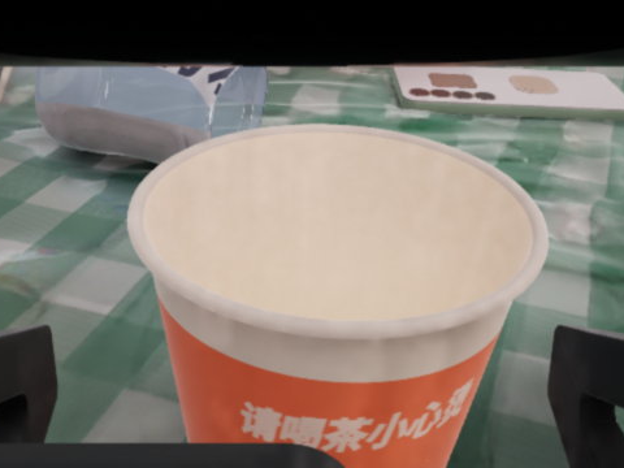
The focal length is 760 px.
### What's the front-to-back distance from the orange paper cup @ (x=364, y=281) to the white rectangular slab @ (x=473, y=99), relative to the camera?
29.6cm.

### Depth estimate for the point at (x=328, y=423), please.
15.1cm.

### closest to cam between the point at (x=528, y=339) and the point at (x=420, y=281)?
The point at (x=420, y=281).

### Is the point at (x=168, y=222) less than 10cm out from the lens? True or false?
False.

### Looking at this photo, what's the depth of the point at (x=614, y=455)?
11.9cm.

### Tell me the distance from the viewpoint to the point at (x=333, y=185).
21.3cm.

### What depth would a depth sensor at the camera report for the point at (x=319, y=255)?
22.2cm.

